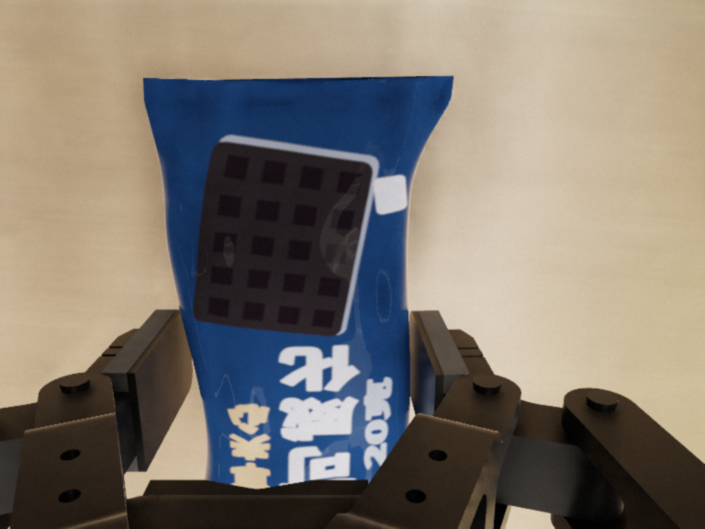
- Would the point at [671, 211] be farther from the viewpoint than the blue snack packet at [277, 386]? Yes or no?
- Yes
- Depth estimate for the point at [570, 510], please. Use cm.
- About 10.3 cm
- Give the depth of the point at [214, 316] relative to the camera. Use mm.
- About 131 mm
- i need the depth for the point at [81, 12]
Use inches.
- About 6.4 in
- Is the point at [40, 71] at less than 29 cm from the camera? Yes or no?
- Yes
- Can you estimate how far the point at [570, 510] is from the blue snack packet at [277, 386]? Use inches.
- About 2.5 in
